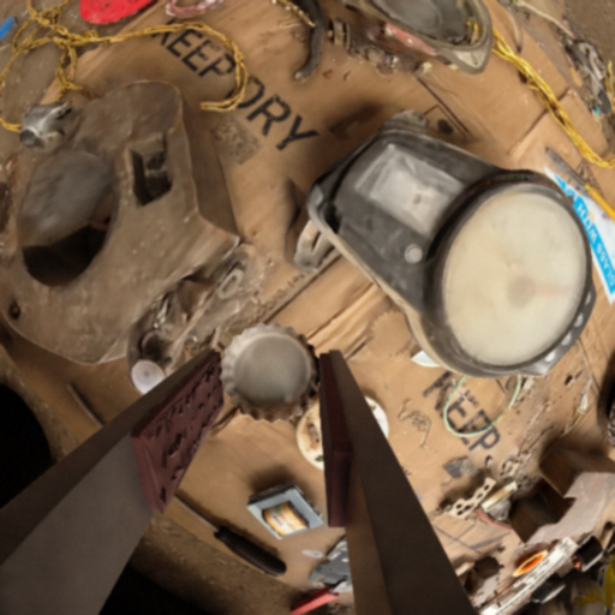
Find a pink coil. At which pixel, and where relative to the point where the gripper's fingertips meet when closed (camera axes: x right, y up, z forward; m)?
(171, 4), offset (-0.093, 0.257, 0.043)

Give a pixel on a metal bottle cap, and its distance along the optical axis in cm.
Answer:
[268, 380], 10.0 cm

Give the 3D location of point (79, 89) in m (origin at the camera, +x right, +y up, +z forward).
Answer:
(-0.179, 0.171, 0.156)

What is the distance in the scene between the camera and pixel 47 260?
137mm

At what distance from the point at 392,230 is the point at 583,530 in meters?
0.488

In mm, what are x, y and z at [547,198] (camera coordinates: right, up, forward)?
(125, 57, 123)

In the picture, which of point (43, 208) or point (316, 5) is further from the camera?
point (316, 5)

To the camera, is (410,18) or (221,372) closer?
(221,372)

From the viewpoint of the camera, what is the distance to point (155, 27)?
15.2cm

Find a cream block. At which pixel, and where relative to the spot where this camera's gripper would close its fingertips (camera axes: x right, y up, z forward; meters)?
(465, 503), offset (0.166, -0.168, 0.138)

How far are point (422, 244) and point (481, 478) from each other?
246 mm

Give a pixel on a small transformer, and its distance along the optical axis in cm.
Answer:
[291,521], 20.4 cm

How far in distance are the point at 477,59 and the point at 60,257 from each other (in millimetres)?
291

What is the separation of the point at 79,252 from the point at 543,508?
20.24 inches

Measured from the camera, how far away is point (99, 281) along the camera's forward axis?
12.0 centimetres

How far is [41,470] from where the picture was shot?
0.652 ft

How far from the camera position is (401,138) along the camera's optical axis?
12.8cm

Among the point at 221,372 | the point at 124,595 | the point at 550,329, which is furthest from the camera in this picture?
the point at 124,595

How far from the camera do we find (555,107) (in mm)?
177

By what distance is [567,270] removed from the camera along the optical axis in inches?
5.30

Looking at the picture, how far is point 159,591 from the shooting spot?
0.259m
